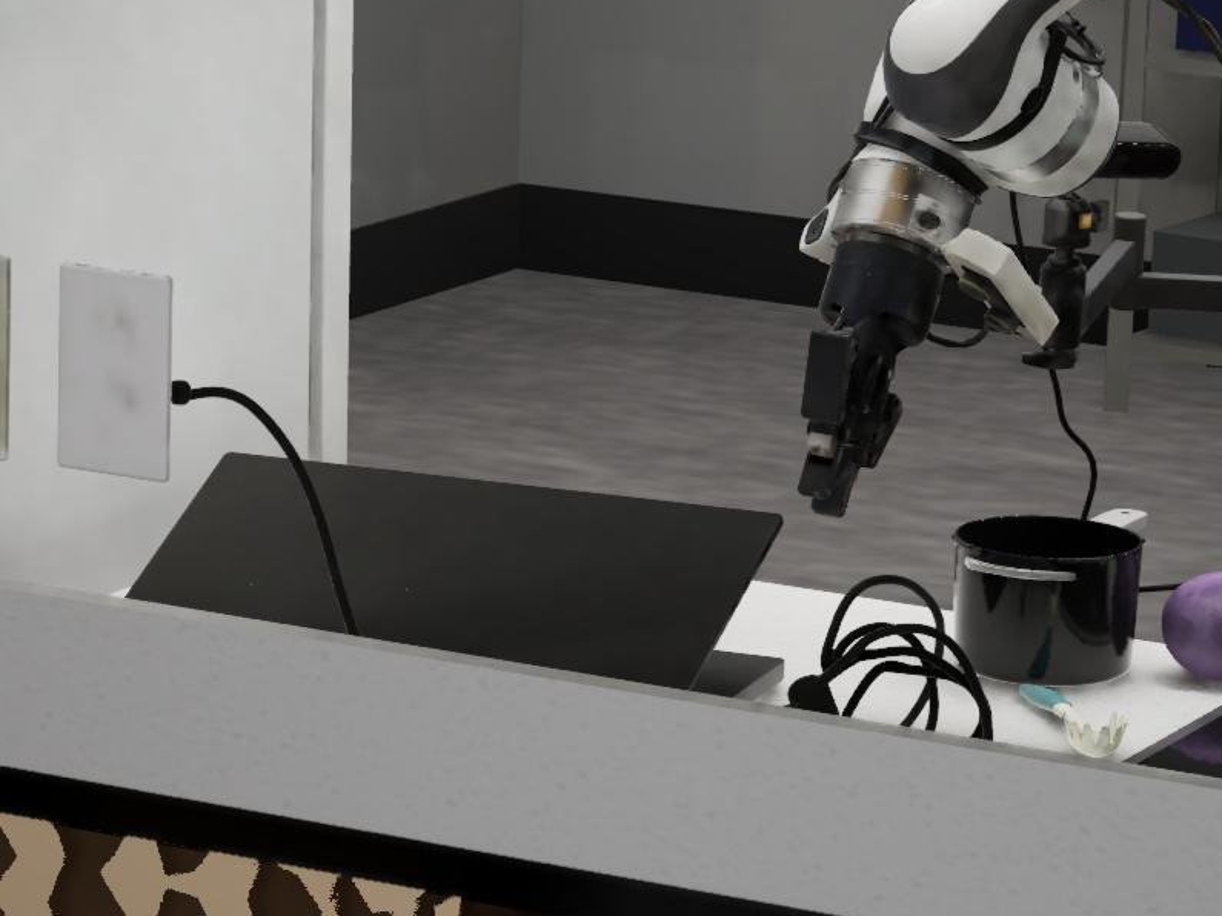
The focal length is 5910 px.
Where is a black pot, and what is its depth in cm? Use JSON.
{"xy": [1013, 569], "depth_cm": 350.0}
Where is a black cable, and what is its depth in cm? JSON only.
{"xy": [864, 586], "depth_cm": 333.9}
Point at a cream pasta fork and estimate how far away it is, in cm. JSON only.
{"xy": [1078, 726], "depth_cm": 341.2}
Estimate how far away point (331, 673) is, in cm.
317.1
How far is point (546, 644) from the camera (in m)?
3.38
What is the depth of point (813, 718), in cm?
305.5
